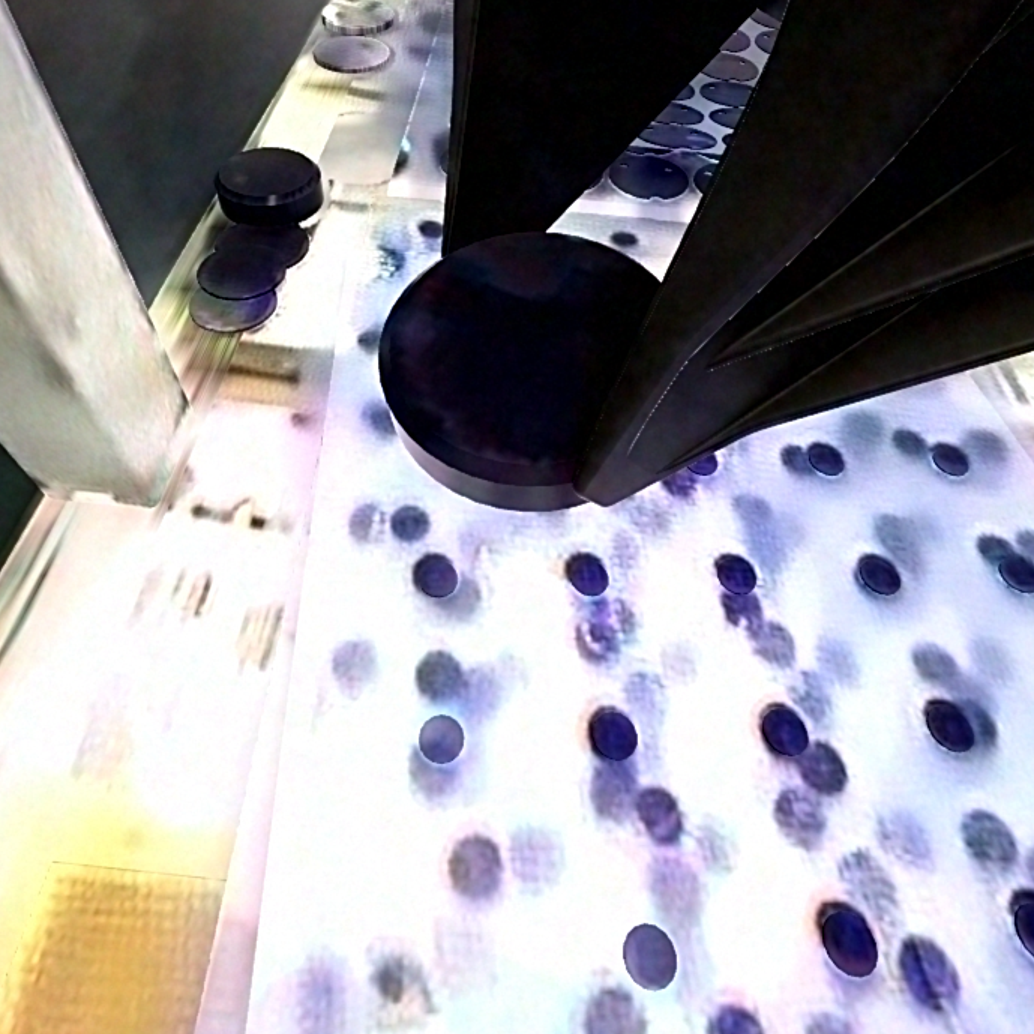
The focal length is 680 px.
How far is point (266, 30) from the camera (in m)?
0.597
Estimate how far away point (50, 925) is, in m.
0.177
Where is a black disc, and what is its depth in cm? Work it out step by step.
Position in the image: (225, 267)
Opposite edges: (196, 271), (286, 271)
Apparent size = 286 - 196 = 90 px
Actual size ≈ 4.4 cm
Distance = focal length × actual size / apparent size = 680 × 4.4 / 90 = 33.2 cm
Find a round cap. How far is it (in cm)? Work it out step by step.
Position in the image: (365, 56)
Opposite edges: (314, 54), (389, 54)
Apparent size = 389 - 314 = 75 px
Actual size ≈ 5.6 cm
Distance = focal length × actual size / apparent size = 680 × 5.6 / 75 = 50.8 cm
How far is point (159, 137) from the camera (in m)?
0.477
